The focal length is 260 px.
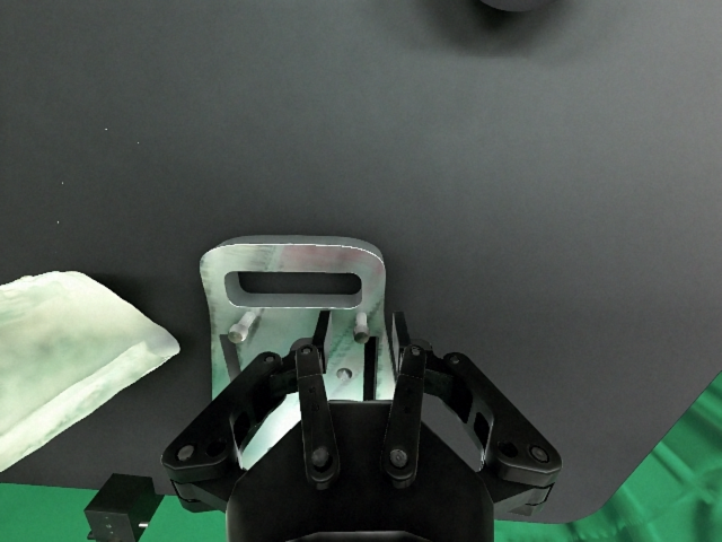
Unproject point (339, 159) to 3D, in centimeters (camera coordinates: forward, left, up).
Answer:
(17.3, 1.4, 7.3)

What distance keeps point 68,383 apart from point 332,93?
0.242 metres

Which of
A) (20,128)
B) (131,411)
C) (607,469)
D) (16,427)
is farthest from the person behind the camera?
(607,469)

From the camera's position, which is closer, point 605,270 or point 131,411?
point 605,270

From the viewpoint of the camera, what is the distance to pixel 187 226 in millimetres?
191

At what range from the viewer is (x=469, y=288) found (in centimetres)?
21.0

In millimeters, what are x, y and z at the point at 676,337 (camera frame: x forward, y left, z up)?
(229, -274, -57)

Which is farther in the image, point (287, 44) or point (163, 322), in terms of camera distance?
point (163, 322)

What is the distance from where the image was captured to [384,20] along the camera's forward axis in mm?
145

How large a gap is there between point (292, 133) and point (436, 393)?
173 millimetres

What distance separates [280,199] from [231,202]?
3.4 cm

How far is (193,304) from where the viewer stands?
0.709 feet

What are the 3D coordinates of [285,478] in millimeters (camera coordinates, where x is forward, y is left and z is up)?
(85, 24, -67)

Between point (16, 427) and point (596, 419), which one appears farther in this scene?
point (596, 419)

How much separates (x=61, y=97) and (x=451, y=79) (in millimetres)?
235

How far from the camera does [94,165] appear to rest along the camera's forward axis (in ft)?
0.572

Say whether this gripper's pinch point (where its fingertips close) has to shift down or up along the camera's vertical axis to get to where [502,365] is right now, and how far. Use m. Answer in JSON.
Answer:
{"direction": "down", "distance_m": 0.052}

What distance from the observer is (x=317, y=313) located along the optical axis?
0.194m

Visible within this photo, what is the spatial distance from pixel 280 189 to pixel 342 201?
0.043 meters

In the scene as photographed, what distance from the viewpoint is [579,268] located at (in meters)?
0.203

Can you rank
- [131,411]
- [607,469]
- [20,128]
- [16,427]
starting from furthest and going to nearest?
[607,469] → [131,411] → [20,128] → [16,427]

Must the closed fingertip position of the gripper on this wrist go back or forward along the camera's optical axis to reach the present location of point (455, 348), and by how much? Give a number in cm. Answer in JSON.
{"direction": "forward", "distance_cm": 4.9}

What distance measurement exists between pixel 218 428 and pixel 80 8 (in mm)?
229

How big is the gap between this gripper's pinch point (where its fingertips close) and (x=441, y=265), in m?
0.075

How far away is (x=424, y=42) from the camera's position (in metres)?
0.149

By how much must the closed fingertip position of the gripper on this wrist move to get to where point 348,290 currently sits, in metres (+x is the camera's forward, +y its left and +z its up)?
(0.027, 0.011, 0.019)

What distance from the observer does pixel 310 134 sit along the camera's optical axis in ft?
0.548
